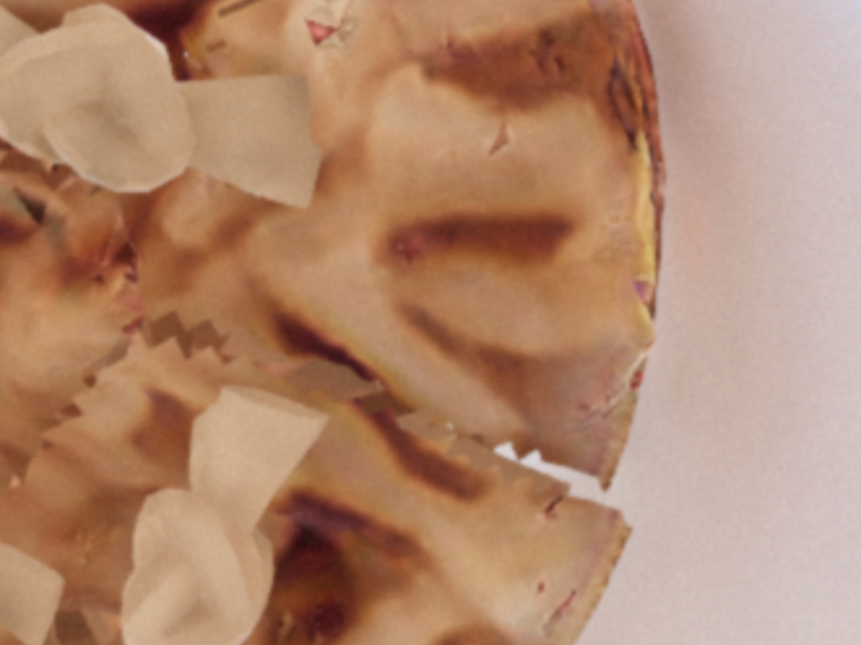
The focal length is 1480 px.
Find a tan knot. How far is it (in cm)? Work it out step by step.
Pixel: (118, 131)
Edges: (70, 163), (123, 13)
Apparent size = √((123 − 70)² + (163 − 13)²) = 159 px
Physical size ≈ 2.2 cm
Depth = focal length × physical size ÷ apparent size = 1480 × 2.2 ÷ 159 = 20.5 cm
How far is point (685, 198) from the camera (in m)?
0.24
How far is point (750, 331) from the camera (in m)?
0.22
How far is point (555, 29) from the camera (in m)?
0.22
